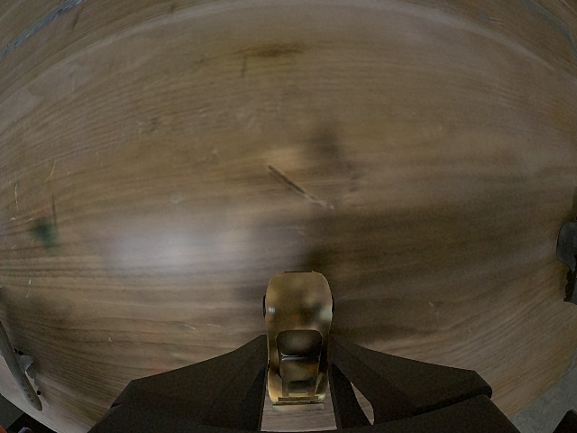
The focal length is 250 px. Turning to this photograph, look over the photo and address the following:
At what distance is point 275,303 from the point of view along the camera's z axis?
9.4cm

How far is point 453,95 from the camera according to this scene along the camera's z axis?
0.392 feet

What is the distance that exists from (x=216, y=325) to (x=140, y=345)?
5.9cm

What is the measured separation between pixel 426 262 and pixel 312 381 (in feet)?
0.29

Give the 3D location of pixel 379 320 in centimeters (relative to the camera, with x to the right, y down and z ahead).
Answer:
(5.1, 5.9, 12.9)

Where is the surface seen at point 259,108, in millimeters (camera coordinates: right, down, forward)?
(-15, -54, 119)

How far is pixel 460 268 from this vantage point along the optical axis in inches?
5.02

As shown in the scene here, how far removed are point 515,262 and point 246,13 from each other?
243 millimetres

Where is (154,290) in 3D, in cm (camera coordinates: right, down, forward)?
(-7.5, 4.2, 12.5)

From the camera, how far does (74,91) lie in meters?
0.11

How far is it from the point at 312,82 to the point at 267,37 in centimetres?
3.8

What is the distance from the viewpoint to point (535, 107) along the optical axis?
0.395ft

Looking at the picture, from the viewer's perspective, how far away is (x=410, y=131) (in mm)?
121

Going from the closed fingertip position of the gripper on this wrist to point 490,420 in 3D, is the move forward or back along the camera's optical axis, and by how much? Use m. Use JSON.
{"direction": "back", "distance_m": 0.084}

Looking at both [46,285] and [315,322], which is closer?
[315,322]

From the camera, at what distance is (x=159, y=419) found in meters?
0.03

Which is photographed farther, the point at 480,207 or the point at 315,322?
the point at 480,207

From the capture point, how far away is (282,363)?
0.09 meters

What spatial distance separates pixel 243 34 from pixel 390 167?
0.359 ft

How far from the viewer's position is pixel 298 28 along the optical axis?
115 millimetres

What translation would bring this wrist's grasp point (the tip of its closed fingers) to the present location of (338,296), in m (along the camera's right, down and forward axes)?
(0.022, -0.017, 0.022)

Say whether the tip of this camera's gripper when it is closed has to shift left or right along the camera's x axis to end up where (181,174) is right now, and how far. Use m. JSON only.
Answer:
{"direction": "left", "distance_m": 0.059}

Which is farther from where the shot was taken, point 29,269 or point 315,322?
point 29,269

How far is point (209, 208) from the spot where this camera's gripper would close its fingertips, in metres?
0.08

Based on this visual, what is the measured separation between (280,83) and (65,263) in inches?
7.03
